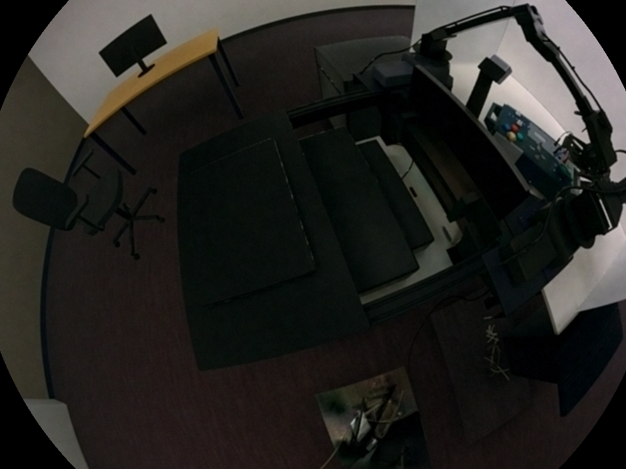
Work out how far pixel 402,233 is from the cart seen at 233,244. Tell me briefly.
Best guess: 0.33 m.

Where along the depth axis is pixel 237,131, counting from the camera? Answer in a sentence.
I'd estimate 0.54 m.

Depth of the cart seen at 233,244 from the viewer? Tell me briefly.
Somewhere near 0.41 m.

In terms of depth, which comes first from the camera: pixel 398,296 or pixel 402,233? Answer in a sentence.
Pixel 398,296 is nearer the lens.

Does the gap between the lens and pixel 365,171 exceed 0.2 m? Return a boolean.
true

Range to pixel 551,258? Tell me briefly.
0.28 m or so.

Pixel 488,124 vs pixel 453,23: is the first one nearer the camera? Return a boolean.
false

